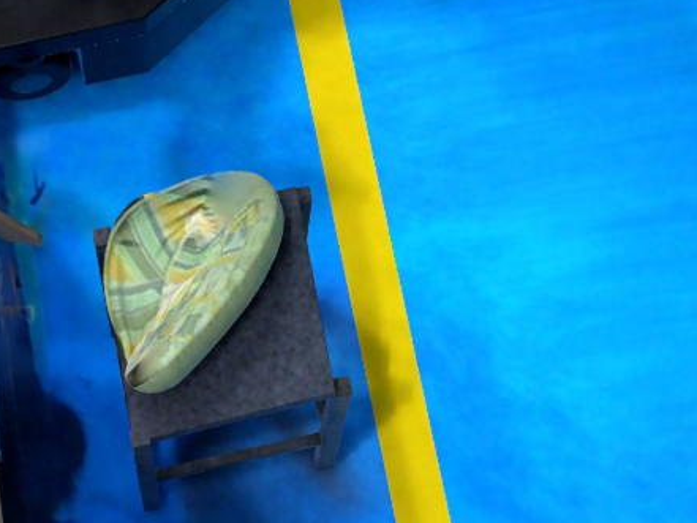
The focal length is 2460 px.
(1) the camera and the cushion located at (176, 259) less than 3 m apart?
Solution: no
(2) Give the depth of the spot at (359, 108) relative to the camera. No need to be exact.
Solution: 5.0 m
(3) What's the depth of the spot at (114, 2) in this frame? No need to be exact.
Solution: 4.7 m
(4) How far does the spot at (97, 138) sit from the cushion located at (176, 259)? No need to be exact.
Solution: 0.7 m
